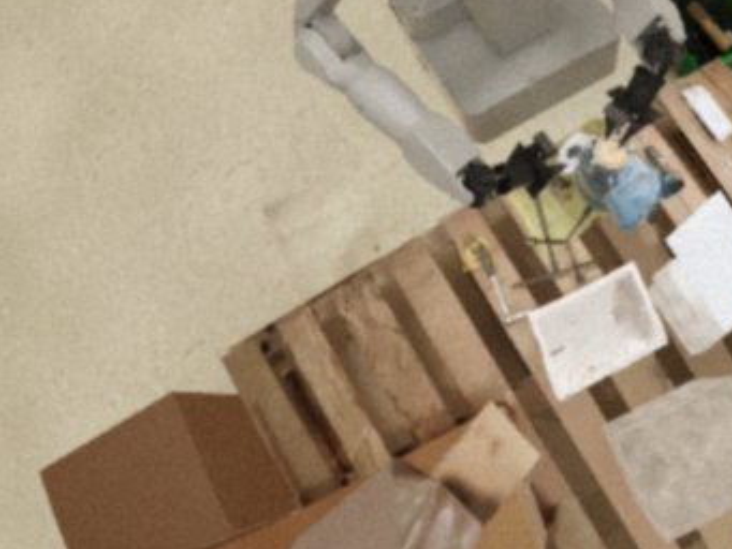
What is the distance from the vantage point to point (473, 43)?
146.5 cm

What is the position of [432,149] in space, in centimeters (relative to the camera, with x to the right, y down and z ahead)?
(11.9, -22.8, 105.4)

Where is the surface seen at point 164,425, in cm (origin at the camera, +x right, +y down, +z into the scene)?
(-43.6, 32.1, 119.4)

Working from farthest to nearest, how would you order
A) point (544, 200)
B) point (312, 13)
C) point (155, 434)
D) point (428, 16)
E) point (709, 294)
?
point (428, 16) → point (544, 200) → point (155, 434) → point (312, 13) → point (709, 294)

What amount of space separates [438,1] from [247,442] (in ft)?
3.907

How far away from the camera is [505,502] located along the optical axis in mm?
932

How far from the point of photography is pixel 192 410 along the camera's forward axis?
4.033 ft

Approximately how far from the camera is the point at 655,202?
1032mm

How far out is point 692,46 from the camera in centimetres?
145.0

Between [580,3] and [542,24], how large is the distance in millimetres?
164

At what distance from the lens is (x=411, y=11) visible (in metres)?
1.415

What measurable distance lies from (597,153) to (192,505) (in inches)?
43.07

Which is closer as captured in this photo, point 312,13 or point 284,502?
point 312,13

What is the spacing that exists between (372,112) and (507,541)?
0.816m

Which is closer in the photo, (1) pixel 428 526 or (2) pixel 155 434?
(1) pixel 428 526

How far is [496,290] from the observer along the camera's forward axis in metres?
1.258

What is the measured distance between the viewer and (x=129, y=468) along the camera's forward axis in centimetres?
120.4
